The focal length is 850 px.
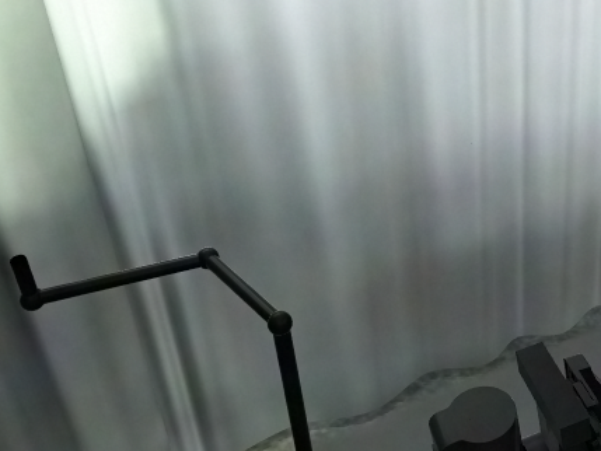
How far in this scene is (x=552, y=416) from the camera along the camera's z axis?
26.00 inches

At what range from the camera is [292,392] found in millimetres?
1024

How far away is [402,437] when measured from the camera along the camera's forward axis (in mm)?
2713

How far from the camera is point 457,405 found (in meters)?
0.70
